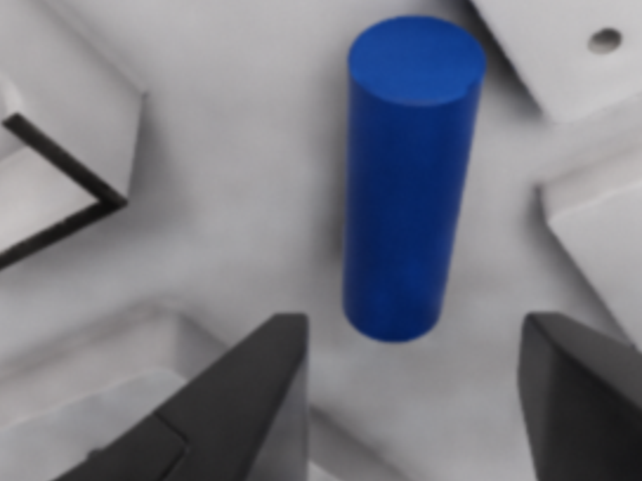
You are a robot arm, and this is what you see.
* **depth order the surface at (x=619, y=274) vs the blue peg at (x=442, y=76) - farther:** The surface at (x=619, y=274).
* **distance from camera to the surface at (x=593, y=472):** 3 inches.
* **Euclidean the surface at (x=156, y=380)–the blue peg at (x=442, y=76):** 3 inches.
* **depth reading for the surface at (x=156, y=380):** 6 inches.
* **measured depth of the surface at (x=548, y=161):** 5 inches.
